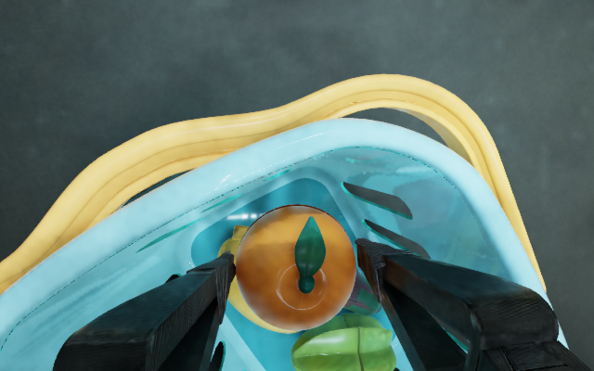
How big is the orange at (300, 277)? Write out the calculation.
Physical size ≈ 5.5 cm
Edge pixels: (268, 213), (323, 323)
Apparent size = √((323 - 268)² + (323 - 213)²) = 123 px
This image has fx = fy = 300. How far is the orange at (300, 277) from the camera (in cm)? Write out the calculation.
Depth = focal length · physical size / apparent size = 300 · 5.5 / 123 = 13.4 cm
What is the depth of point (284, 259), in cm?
12.3
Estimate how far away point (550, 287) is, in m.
0.259
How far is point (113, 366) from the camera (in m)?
0.065
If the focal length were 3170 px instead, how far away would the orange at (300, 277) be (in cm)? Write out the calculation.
Depth = focal length · physical size / apparent size = 3170 · 5.5 / 123 = 141.7 cm
